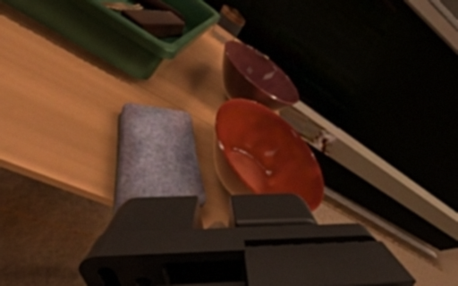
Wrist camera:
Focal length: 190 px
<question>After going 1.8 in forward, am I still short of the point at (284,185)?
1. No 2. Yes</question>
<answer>2.</answer>
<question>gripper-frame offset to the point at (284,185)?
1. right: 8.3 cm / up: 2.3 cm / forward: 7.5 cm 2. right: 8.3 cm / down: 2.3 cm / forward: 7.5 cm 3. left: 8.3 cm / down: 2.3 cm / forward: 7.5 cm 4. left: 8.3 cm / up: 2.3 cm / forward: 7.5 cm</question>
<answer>2.</answer>
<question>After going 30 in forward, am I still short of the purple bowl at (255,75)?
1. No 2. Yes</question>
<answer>1.</answer>
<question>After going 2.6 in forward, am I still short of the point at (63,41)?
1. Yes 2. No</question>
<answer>1.</answer>
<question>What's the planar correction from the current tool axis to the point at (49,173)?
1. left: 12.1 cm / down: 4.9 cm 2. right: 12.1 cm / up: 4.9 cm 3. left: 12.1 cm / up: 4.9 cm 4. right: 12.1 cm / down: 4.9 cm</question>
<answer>3.</answer>
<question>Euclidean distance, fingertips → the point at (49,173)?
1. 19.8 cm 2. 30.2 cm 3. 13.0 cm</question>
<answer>3.</answer>
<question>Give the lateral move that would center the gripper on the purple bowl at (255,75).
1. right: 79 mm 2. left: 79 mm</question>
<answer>1.</answer>
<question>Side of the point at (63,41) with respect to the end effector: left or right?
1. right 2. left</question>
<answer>2.</answer>
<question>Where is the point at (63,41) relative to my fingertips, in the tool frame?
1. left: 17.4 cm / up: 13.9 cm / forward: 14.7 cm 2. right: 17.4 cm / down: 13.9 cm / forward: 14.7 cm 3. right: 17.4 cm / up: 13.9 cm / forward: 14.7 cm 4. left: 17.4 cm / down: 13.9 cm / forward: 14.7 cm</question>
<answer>1.</answer>
